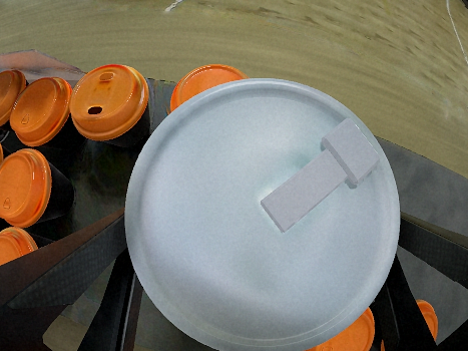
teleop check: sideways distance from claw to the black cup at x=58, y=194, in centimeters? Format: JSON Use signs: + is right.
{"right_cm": -19.7}

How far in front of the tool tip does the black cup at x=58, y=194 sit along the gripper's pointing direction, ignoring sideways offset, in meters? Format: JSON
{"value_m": 0.136}

